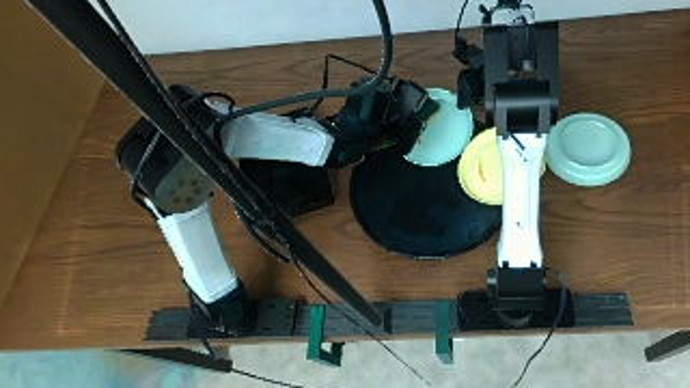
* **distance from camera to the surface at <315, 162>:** 67.9 cm
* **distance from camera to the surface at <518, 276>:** 56.1 cm
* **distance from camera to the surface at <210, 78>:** 127.1 cm
